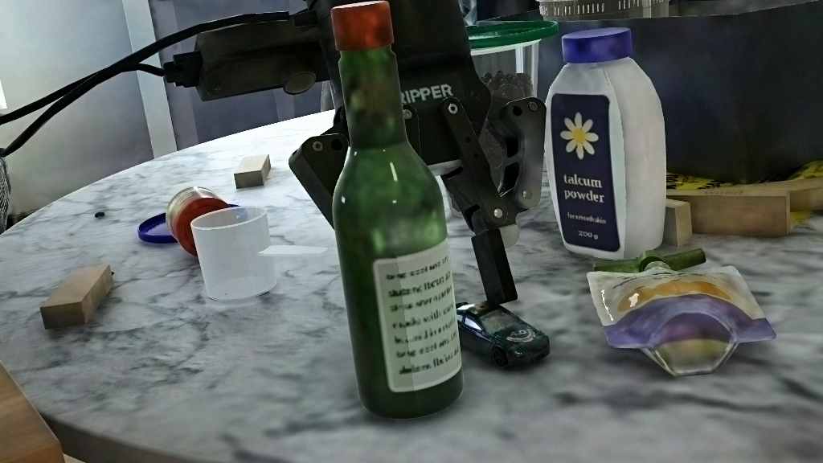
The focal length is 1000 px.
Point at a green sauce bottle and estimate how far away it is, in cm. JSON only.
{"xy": [398, 296], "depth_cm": 41.8}
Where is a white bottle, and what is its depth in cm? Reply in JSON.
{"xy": [628, 204], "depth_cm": 58.3}
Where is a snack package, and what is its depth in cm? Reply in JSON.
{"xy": [666, 323], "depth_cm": 44.5}
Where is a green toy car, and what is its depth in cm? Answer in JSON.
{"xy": [481, 336], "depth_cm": 48.6}
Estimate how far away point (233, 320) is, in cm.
58.8
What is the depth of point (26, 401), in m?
0.381
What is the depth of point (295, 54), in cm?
56.6
